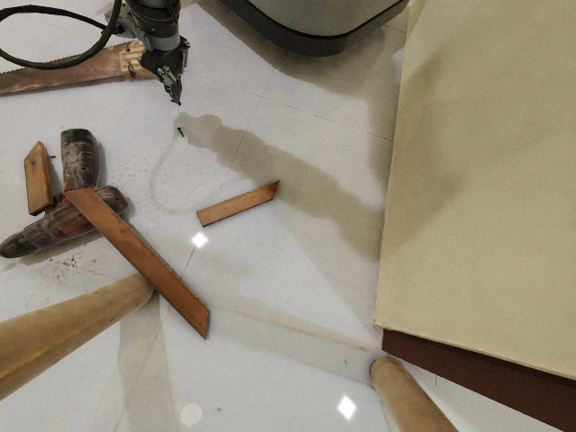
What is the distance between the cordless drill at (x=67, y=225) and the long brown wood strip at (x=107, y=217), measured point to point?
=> 0.058 m
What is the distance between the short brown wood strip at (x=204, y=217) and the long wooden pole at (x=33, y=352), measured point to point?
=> 0.271 m
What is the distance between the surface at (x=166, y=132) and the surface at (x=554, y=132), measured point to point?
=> 0.610 m
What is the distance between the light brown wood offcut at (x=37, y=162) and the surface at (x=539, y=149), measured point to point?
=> 0.741 m
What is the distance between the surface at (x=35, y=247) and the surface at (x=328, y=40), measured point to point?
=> 0.706 m
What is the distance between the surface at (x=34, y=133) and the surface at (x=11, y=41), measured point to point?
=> 0.274 m
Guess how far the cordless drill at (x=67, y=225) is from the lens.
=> 0.344 m
